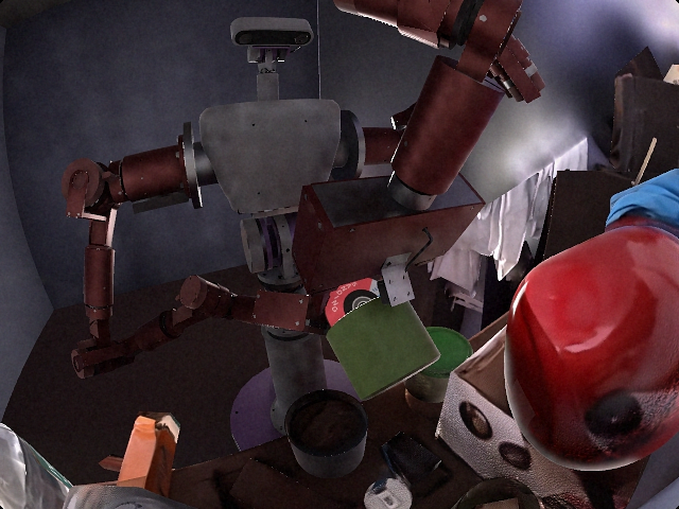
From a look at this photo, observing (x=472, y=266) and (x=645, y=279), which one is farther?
(x=472, y=266)

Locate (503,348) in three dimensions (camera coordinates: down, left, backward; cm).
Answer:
(12.8, -22.4, -34.0)

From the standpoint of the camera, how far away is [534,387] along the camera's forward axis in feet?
0.65

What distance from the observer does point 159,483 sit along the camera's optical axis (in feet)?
0.89

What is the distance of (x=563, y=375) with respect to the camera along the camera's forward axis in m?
0.18

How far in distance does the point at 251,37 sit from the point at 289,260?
455 millimetres

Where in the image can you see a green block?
[387,340]

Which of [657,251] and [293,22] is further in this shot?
[293,22]

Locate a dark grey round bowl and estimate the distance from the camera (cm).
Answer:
(333,440), 32.9 cm

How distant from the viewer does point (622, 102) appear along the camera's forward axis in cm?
34.4

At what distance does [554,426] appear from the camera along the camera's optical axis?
167 mm

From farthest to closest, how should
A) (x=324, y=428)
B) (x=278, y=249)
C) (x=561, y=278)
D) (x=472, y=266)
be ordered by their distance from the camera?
(x=472, y=266), (x=278, y=249), (x=324, y=428), (x=561, y=278)

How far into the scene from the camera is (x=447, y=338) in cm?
47.8

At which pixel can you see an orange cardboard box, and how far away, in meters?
(153, 476), 0.268 meters

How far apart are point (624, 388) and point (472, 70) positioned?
235 mm

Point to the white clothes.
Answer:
(481, 238)

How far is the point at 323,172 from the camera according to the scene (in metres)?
0.56

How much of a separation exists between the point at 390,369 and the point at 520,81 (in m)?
0.44

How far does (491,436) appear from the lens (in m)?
0.27

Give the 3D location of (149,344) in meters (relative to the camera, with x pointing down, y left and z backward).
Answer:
(0.183, 0.388, -0.486)

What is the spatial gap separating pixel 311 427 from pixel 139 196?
492 mm
